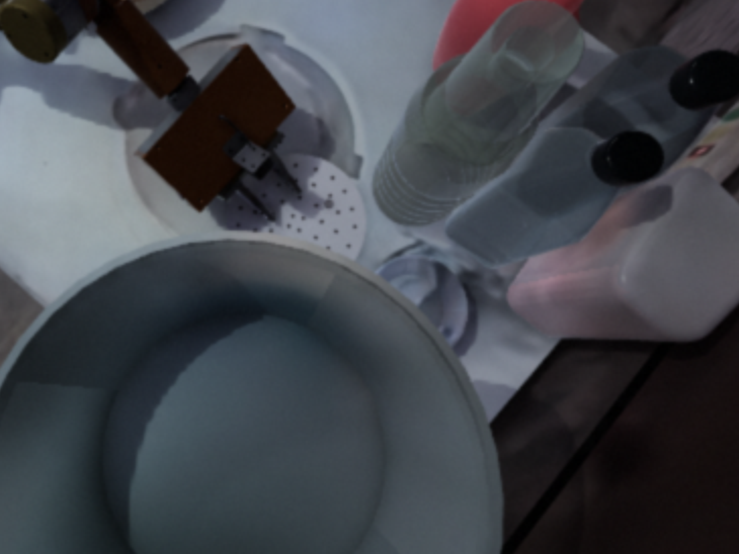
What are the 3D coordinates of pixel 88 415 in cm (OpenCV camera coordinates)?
(-18.7, 9.1, 29.5)

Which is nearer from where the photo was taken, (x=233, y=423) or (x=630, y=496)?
(x=233, y=423)

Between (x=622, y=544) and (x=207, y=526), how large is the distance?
29.1 centimetres

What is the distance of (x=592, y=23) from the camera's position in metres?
1.506

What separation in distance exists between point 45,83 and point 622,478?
737 mm

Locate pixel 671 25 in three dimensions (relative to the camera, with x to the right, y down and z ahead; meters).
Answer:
(0.778, -0.682, 1.541)

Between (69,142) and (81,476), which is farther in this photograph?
(69,142)

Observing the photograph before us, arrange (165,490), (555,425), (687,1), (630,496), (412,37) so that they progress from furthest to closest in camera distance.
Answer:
(687,1)
(412,37)
(555,425)
(630,496)
(165,490)

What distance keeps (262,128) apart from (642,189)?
0.354 metres

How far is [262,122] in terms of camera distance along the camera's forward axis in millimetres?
511

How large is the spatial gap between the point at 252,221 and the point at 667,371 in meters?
0.432

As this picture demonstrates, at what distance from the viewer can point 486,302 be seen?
62.3 centimetres

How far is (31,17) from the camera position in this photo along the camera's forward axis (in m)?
0.329

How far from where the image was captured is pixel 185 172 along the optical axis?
47.6cm

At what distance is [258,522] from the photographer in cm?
32.6

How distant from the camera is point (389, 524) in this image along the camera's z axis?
1.070ft

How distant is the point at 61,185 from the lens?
551mm
